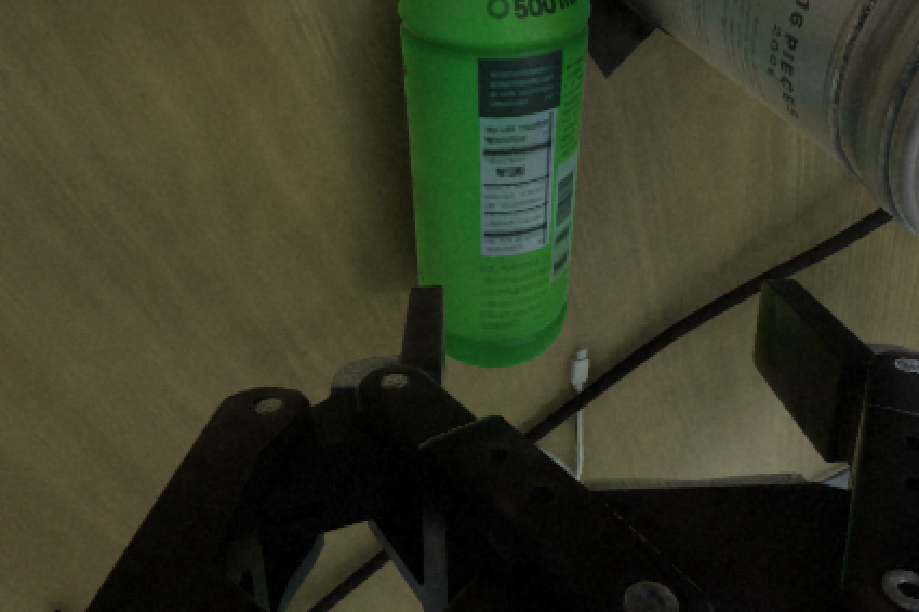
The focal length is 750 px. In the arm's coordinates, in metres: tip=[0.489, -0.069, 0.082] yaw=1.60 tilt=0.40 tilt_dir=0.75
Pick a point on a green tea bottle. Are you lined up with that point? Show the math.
Green tea bottle: pixel (520, 46)
Spot straight below the gripper: (475, 115)
Gap right in the picture ≈ 0.014 m
Gap up in the picture ≈ 0.024 m
Picture right, in the arm's axes = (cos(yaw), sin(yaw)) = (cos(1.60), sin(1.60)) = (-0.029, 1.000)
Picture up, in the arm's axes = (-sin(yaw), cos(yaw)) = (-1.000, -0.029)
Move = gap right × picture right + gap up × picture up = 0.014 × (-0.029, 1.000) + 0.024 × (-1.000, -0.029) = (-0.024, 0.013) m
Target = tip + move = (0.489, -0.069) + (-0.024, 0.013) = (0.465, -0.056) m
Distance to move = √((-0.024)² + 0.013²) = 0.027 m
Lined up (within 0.02 m)? 0.027 ≥ 0.02, so no
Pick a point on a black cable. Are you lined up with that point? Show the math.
Black cable: pixel (608, 381)
Spot straight below the gripper: (475, 115)
Gap right in the picture ≈ 0.093 m
Gap up in the picture ≈ -0.217 m
Picture right, in the arm's axes = (cos(yaw), sin(yaw)) = (cos(1.60), sin(1.60)) = (-0.029, 1.000)
Picture up, in the arm's axes = (-sin(yaw), cos(yaw)) = (-1.000, -0.029)
Move = gap right × picture right + gap up × picture up = 0.093 × (-0.029, 1.000) + (-0.217) × (-1.000, -0.029) = (0.214, 0.099) m
Target = tip + move = (0.489, -0.069) + (0.214, 0.099) = (0.703, 0.030) m
Distance to move = √(0.214² + 0.099²) = 0.236 m
Lined up (within 0.02 m)? 0.236 ≥ 0.02, so no
